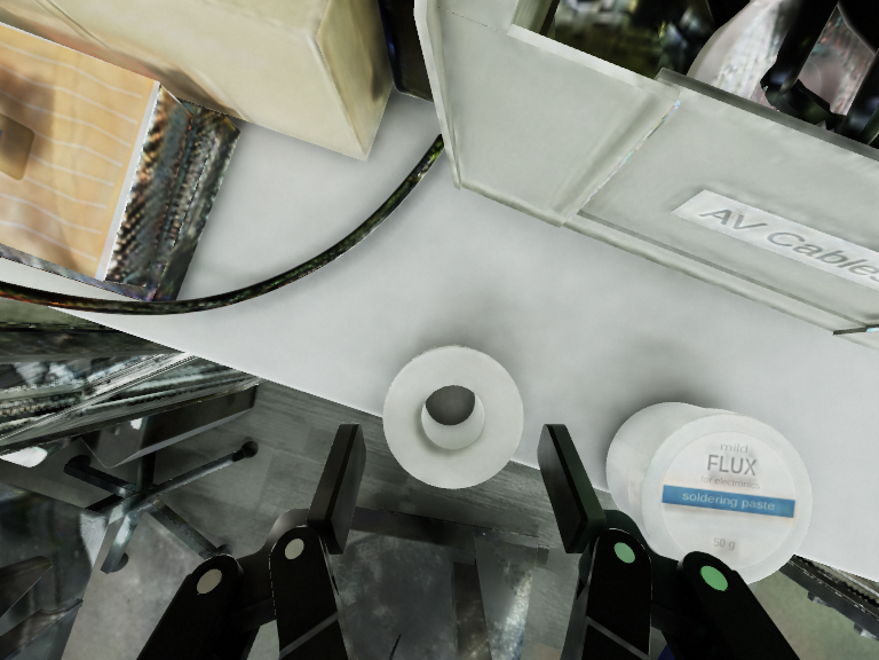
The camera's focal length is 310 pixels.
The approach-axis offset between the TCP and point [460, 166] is 25 millimetres.
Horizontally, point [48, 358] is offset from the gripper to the left.
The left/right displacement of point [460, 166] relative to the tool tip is 2 millimetres right.
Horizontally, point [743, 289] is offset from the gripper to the right.
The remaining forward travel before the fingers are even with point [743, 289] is 8 millimetres.
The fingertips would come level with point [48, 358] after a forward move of 76 millimetres.
